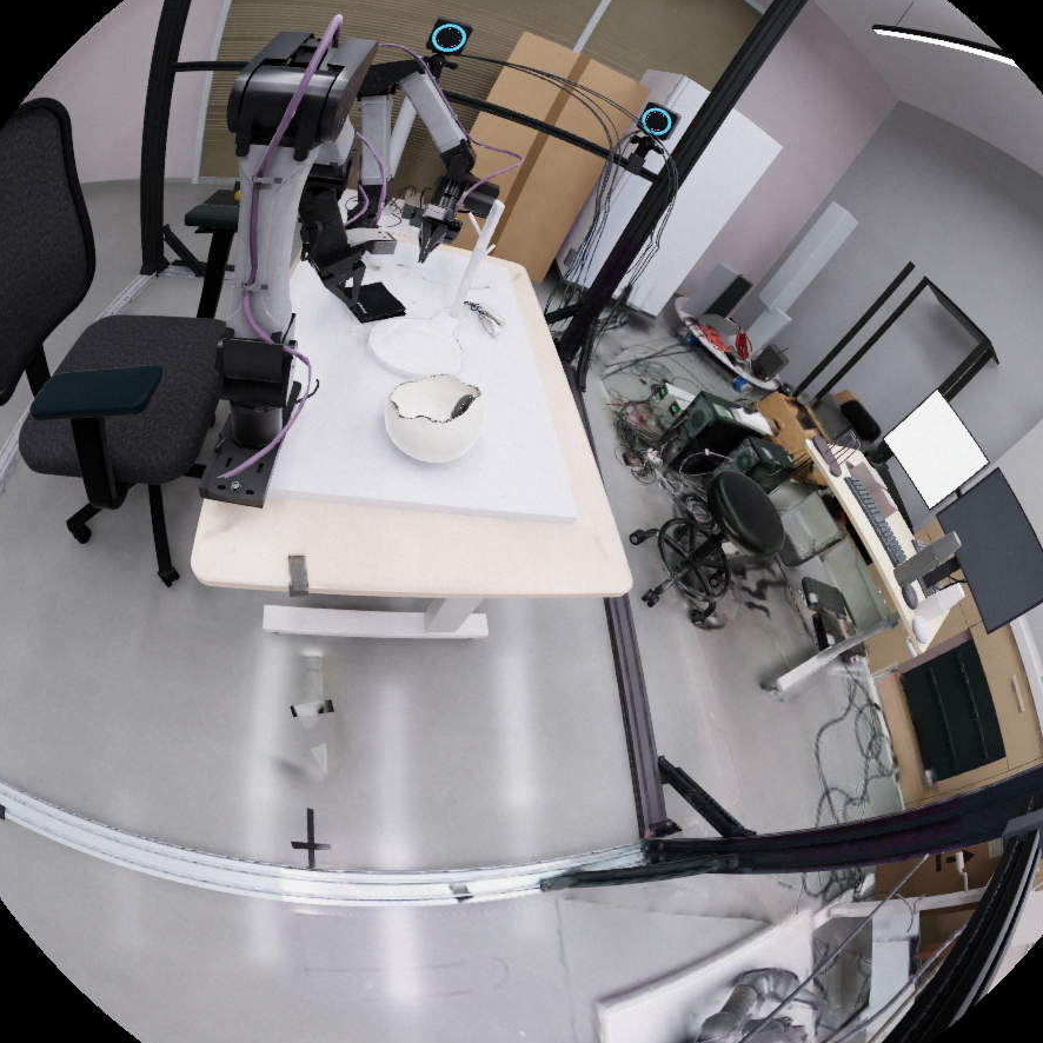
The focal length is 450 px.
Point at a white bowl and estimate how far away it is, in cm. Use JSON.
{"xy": [426, 409], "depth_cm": 64.1}
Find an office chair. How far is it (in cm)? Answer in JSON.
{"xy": [103, 409], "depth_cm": 37.7}
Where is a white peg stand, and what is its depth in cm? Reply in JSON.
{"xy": [411, 357], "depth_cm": 69.9}
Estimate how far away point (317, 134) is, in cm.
23.3
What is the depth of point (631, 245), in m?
1.63
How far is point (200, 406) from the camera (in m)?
0.71
